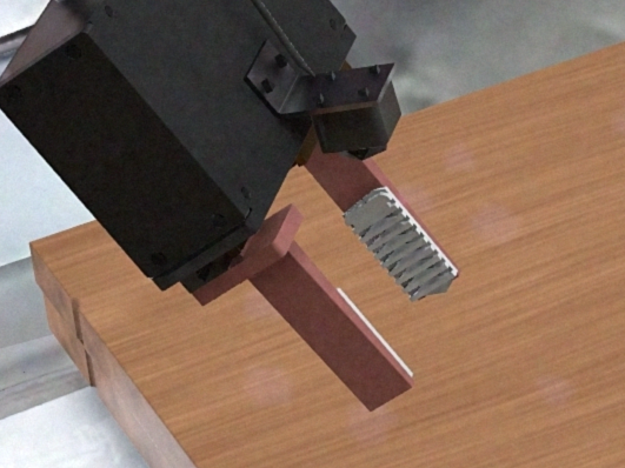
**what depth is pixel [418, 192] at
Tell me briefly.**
1.90 meters from the camera.

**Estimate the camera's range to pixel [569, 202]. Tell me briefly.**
Depth: 1.88 meters.

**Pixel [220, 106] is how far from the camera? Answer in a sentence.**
It's about 1.31 meters away.

